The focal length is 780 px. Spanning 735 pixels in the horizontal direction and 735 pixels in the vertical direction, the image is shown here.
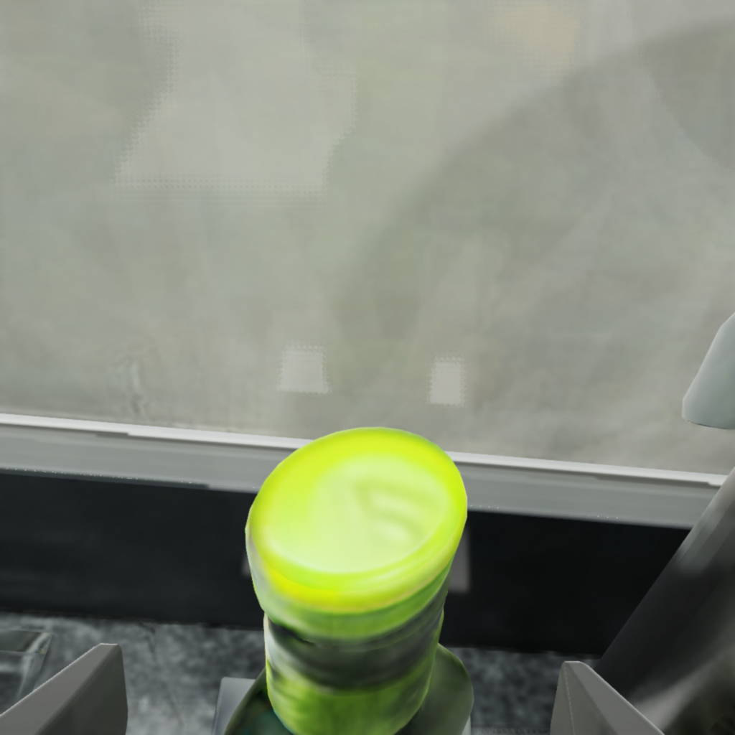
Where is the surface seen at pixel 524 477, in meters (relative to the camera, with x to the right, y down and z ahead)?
(0.052, 0.037, 0.261)

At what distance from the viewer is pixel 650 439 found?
0.835 feet

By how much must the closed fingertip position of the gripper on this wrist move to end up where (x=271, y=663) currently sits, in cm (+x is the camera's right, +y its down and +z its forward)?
(-1.2, 0.5, 2.3)

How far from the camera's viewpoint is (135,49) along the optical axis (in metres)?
0.17

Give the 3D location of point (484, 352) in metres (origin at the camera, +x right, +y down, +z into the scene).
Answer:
(0.035, -0.004, 0.231)

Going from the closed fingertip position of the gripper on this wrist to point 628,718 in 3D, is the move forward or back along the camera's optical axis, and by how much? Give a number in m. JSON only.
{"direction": "back", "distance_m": 0.020}

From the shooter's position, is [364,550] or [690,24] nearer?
[364,550]

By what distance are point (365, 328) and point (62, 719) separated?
155 mm

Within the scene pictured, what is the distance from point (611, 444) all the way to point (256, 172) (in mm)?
147

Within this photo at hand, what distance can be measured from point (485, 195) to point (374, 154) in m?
0.03

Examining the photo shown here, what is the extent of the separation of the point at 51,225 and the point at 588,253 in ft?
0.47

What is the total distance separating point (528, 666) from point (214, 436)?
16.2cm

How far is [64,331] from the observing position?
0.24 meters

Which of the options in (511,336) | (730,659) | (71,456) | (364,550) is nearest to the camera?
(364,550)

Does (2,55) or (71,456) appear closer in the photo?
(2,55)

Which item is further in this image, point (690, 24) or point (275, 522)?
point (690, 24)

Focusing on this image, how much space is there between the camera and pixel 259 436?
26.7 centimetres

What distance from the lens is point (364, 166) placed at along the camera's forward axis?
0.19 metres

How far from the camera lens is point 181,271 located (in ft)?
0.71

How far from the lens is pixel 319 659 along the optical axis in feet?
0.38

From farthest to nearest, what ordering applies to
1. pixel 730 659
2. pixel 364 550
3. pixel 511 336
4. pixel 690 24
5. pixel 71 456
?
pixel 71 456 > pixel 511 336 > pixel 690 24 > pixel 730 659 > pixel 364 550

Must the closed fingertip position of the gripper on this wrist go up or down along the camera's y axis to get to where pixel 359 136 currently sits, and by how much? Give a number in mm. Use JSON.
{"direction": "up", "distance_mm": 98}

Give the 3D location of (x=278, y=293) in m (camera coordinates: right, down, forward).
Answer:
(-0.025, -0.021, 0.219)

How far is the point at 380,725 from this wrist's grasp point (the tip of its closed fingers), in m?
0.03

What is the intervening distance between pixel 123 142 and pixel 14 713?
14.0 centimetres

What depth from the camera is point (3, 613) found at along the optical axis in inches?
12.77

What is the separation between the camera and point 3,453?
0.845 feet
